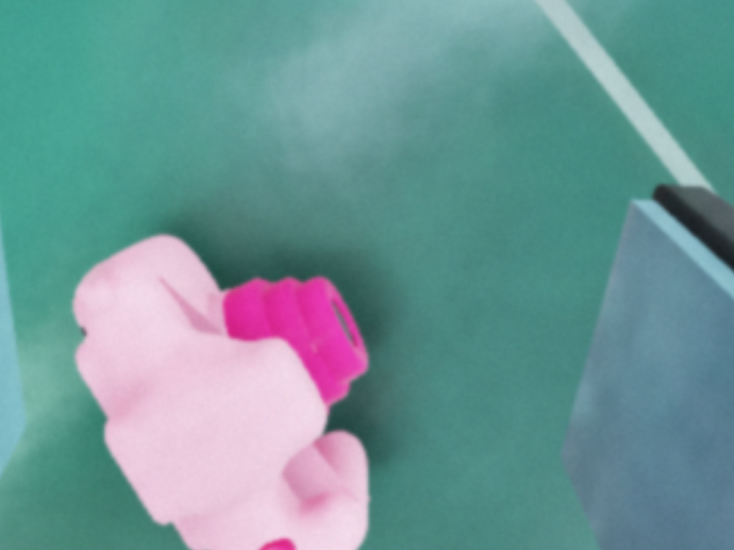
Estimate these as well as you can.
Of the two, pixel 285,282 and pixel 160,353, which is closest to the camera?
pixel 160,353
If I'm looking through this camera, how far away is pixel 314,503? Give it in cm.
15.3 cm
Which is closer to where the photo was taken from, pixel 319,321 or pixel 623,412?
pixel 623,412
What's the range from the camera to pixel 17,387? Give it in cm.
6.8 cm
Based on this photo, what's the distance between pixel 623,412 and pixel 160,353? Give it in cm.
9.4 cm
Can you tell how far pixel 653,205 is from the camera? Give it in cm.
6.4 cm
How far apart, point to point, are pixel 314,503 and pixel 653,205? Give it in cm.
11.0 cm
